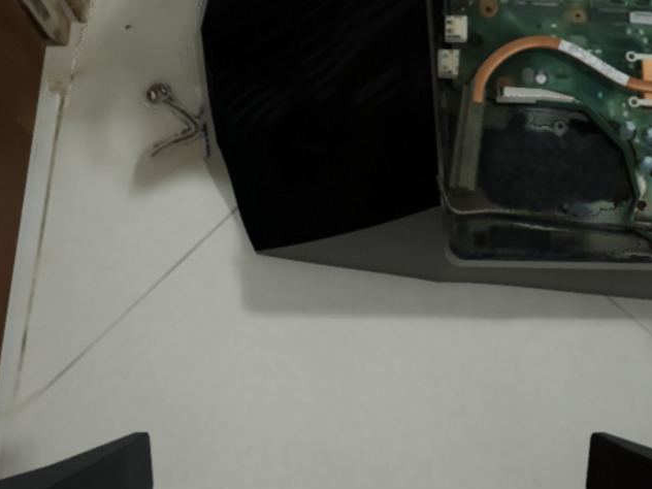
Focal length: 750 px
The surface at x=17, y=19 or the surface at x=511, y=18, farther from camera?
The surface at x=17, y=19
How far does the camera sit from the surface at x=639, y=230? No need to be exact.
38 cm
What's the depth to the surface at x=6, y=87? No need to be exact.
58 cm
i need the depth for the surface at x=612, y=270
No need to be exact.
52 cm
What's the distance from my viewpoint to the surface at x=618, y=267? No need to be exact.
39 cm
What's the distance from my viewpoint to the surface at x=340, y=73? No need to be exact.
51 cm
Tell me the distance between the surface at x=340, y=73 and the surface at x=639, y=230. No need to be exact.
23 cm
